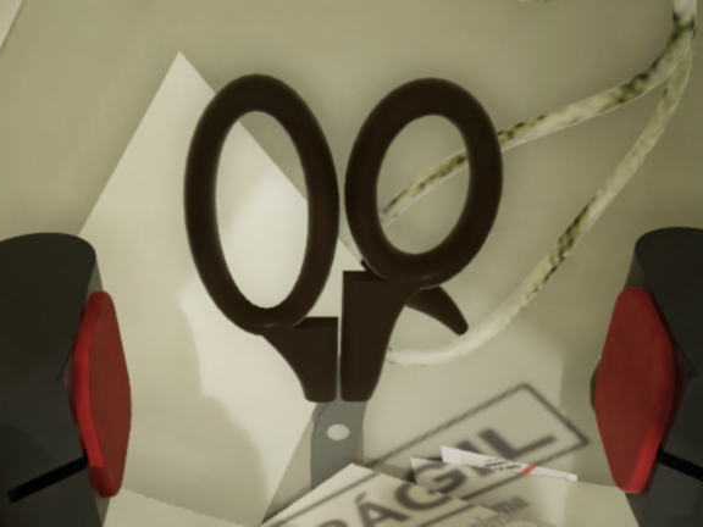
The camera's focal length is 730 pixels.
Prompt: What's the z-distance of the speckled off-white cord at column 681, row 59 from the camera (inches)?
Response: Depth: 5.9 inches.

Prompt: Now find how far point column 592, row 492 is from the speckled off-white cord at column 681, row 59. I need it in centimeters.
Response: Estimated: 12.6 centimeters.

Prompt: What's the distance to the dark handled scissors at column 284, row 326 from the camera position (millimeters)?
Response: I'd estimate 169 millimeters.

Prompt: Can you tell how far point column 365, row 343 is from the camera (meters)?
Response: I'd estimate 0.173 meters.

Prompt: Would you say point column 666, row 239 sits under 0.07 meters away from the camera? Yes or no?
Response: No.

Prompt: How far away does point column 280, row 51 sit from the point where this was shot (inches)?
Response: Roughly 5.8 inches.

